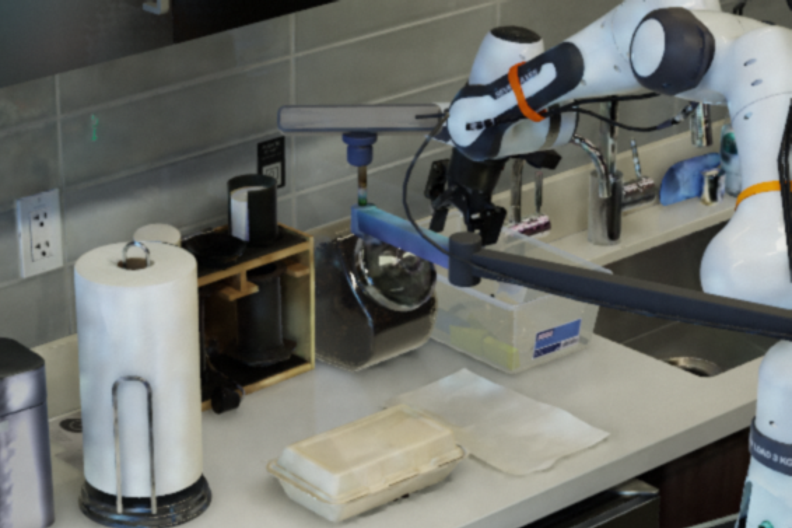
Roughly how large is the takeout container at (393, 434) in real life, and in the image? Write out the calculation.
Physical size ≈ 22.4 cm
Opposite edges: (287, 493), (451, 428)
Size in pixels = √((451 - 287)² + (493 - 428)²) = 176 px
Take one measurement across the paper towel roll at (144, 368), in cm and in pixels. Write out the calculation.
Physical size ≈ 14.6 cm
Opposite edges: (79, 371), (199, 366)
Size in pixels = √((199 - 79)² + (371 - 366)²) = 120 px
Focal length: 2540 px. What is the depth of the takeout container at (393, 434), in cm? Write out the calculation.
Depth = focal length × physical size / size in pixels = 2540 × 22.4 / 176 = 323.3 cm
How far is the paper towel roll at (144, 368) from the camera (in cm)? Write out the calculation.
Depth = focal length × physical size / size in pixels = 2540 × 14.6 / 120 = 309.0 cm
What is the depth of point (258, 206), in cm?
343.0
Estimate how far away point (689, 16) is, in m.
2.97
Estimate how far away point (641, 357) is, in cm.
356.8
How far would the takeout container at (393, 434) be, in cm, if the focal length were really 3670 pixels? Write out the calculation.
Depth = focal length × physical size / size in pixels = 3670 × 22.4 / 176 = 467.1 cm
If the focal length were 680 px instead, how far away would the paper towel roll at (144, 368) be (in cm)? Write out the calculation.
Depth = focal length × physical size / size in pixels = 680 × 14.6 / 120 = 82.7 cm
